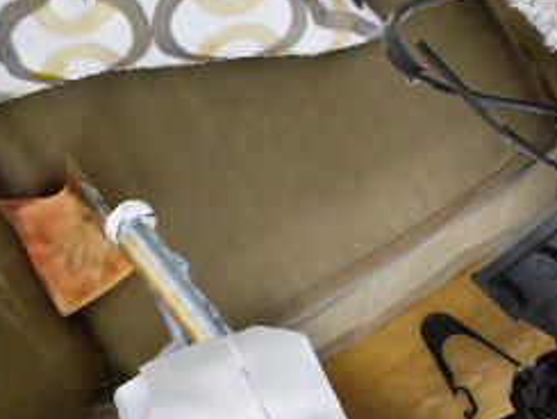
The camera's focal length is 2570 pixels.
| the white cloth @ 183,388 observed depth | 4.3 feet |
| range the white cloth @ 183,388 to the clothes hanging rack @ 192,317 | 0.5 feet |
| nearest pick (the black hanger @ 435,331, the clothes hanging rack @ 192,317) | the clothes hanging rack |
| the spot at 85,178 depth from viewpoint | 8.8 feet |
